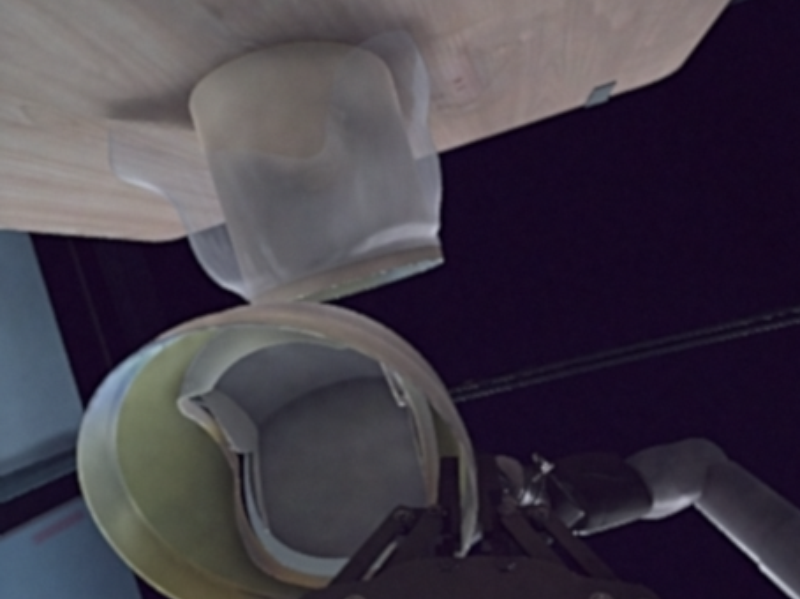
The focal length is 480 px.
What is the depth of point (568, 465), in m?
0.616
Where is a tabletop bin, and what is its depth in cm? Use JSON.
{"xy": [344, 129], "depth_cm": 23.9}
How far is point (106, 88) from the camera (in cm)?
25.1
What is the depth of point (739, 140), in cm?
134.8
